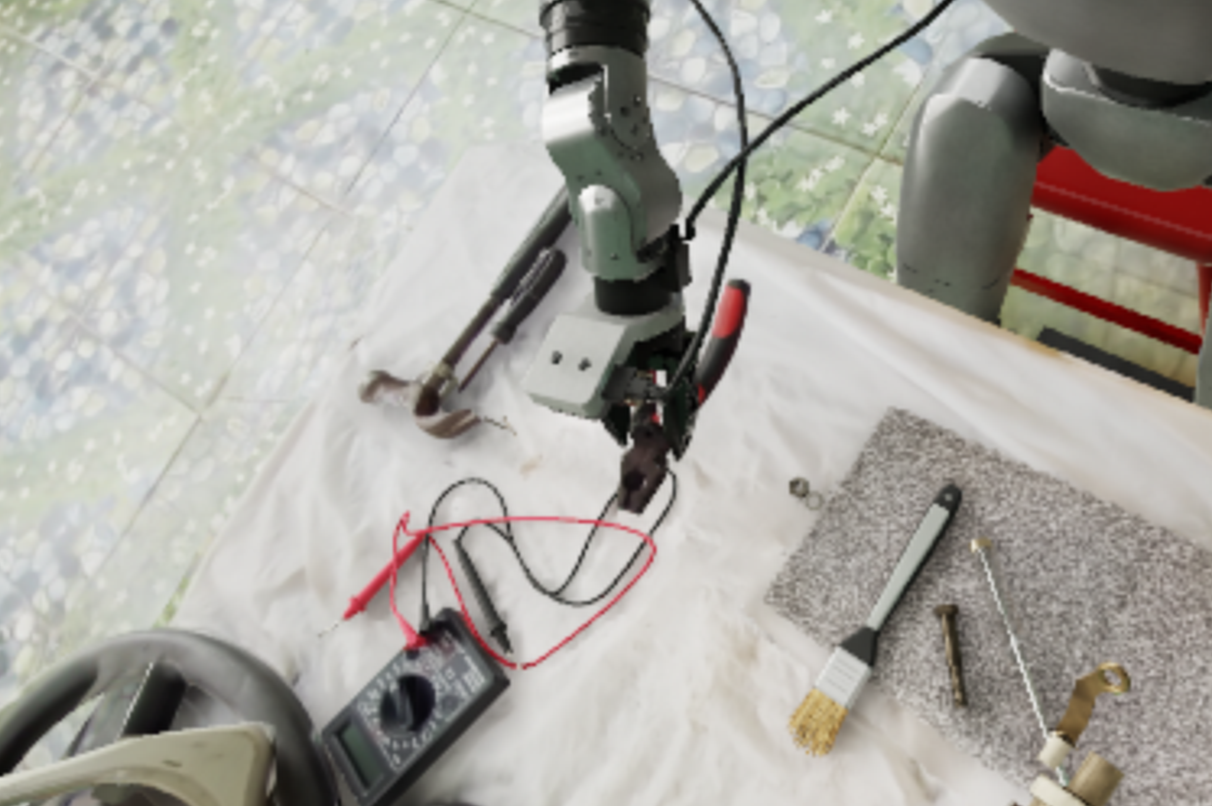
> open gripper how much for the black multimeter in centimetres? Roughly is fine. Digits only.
8
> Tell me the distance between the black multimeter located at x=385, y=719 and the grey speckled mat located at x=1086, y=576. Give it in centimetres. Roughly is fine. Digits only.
48
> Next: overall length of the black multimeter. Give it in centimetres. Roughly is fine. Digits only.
13
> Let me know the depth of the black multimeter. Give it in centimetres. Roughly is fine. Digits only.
80
